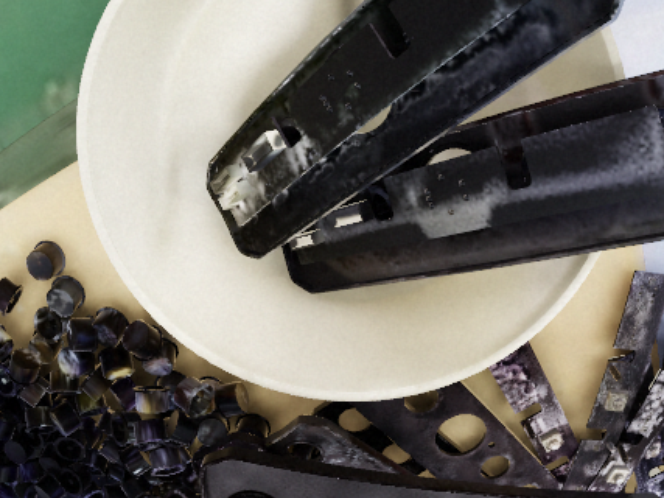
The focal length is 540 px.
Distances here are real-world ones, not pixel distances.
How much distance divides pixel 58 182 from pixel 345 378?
17.5cm

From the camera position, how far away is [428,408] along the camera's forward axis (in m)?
0.276

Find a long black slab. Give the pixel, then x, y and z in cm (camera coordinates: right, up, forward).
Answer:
[569, 171], at (7.1, 2.4, 15.0)

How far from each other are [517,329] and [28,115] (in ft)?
0.808

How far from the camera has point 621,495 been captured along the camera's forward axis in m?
0.177

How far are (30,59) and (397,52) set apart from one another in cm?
18.5

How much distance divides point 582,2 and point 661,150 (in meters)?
0.047

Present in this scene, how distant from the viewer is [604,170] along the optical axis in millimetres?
143

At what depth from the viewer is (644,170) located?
0.444 feet

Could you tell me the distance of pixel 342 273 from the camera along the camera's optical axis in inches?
9.13

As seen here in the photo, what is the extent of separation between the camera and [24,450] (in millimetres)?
274

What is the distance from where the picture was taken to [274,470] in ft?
0.572

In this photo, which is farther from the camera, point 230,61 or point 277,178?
point 230,61

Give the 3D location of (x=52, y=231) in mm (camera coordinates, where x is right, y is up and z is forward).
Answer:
(-147, 11, 258)

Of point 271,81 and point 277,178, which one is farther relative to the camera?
point 271,81

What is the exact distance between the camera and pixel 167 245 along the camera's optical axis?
0.665 feet

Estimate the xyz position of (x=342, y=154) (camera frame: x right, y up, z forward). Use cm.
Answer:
(0.4, 3.4, 19.0)
